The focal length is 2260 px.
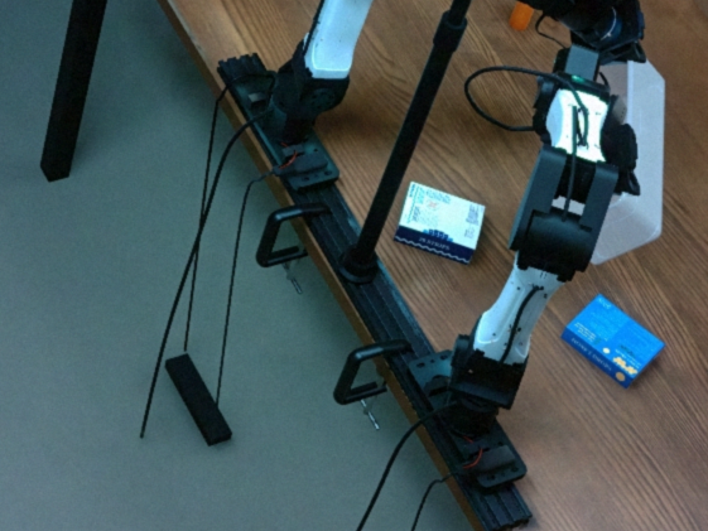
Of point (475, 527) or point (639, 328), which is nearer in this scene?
point (475, 527)

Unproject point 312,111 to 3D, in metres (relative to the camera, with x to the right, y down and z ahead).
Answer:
(-0.055, -0.203, 2.979)

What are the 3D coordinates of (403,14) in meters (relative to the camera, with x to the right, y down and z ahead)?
(0.072, -0.367, 3.301)

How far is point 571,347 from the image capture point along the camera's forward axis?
299.5cm

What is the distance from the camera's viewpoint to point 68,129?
381.0cm

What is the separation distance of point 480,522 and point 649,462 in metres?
0.260

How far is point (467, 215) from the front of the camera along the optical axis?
304.5 cm

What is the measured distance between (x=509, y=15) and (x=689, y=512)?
0.858 meters

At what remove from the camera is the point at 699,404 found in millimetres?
2988

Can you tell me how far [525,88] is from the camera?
326.8cm

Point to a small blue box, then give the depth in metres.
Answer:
(637, 346), 2.990 metres

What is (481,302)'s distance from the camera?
300.5 centimetres

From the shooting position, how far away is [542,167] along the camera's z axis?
8.272 feet

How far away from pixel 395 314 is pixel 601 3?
491 millimetres

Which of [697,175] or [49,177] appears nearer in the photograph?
[697,175]

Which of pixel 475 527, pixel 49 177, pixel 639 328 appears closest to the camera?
pixel 475 527

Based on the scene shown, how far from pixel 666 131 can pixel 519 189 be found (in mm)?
278

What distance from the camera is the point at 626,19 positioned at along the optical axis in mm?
2999
